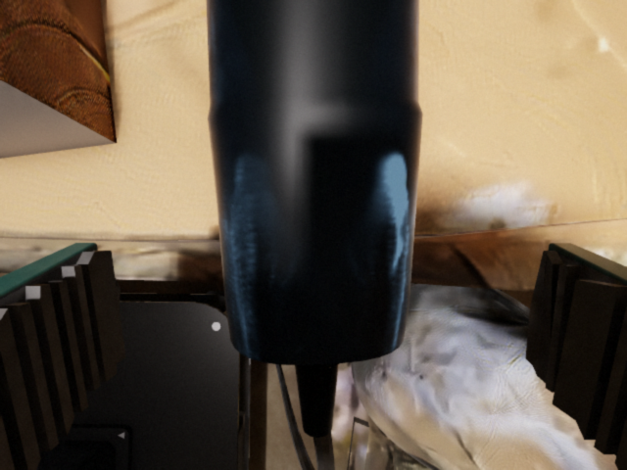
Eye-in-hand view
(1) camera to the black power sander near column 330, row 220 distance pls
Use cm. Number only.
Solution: 9.8
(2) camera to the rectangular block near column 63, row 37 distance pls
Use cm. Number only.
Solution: 13.5
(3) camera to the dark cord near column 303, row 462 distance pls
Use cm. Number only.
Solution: 23.7
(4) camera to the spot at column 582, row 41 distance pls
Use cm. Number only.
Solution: 16.8
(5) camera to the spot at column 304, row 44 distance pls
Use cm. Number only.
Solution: 9.1
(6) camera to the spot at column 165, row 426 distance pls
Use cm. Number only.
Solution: 55.6
